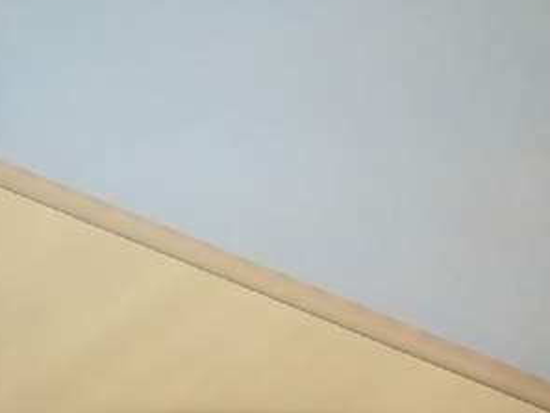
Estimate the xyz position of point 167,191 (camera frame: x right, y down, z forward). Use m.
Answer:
(-0.024, -0.003, 0.745)

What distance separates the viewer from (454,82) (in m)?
0.796

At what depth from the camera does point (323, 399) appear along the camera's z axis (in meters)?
0.585

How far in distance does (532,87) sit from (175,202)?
0.105m

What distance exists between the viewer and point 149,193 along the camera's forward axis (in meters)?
0.744

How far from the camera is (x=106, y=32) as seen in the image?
807 millimetres

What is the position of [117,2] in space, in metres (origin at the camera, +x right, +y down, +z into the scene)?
(-0.039, -0.051, 0.820)

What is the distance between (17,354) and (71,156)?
0.554 ft

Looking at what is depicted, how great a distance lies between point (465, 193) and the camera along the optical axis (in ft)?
2.469

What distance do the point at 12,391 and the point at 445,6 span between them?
0.277 metres

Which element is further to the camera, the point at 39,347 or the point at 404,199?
the point at 404,199

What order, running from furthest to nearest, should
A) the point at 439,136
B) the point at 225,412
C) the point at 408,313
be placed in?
1. the point at 439,136
2. the point at 408,313
3. the point at 225,412

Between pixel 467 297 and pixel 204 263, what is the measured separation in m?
0.110

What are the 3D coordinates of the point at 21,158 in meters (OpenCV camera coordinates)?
(-0.058, -0.011, 0.753)

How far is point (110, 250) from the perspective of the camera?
62.2 centimetres

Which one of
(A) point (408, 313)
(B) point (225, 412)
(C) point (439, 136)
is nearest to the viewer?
(B) point (225, 412)

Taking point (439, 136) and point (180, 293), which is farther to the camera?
point (439, 136)

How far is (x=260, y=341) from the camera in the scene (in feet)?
1.966

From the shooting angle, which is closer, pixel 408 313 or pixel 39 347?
pixel 39 347

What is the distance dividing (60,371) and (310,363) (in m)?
0.045

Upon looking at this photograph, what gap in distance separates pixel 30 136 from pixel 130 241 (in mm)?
141

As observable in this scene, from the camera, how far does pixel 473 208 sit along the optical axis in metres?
0.747

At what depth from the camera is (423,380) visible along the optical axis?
59.2cm
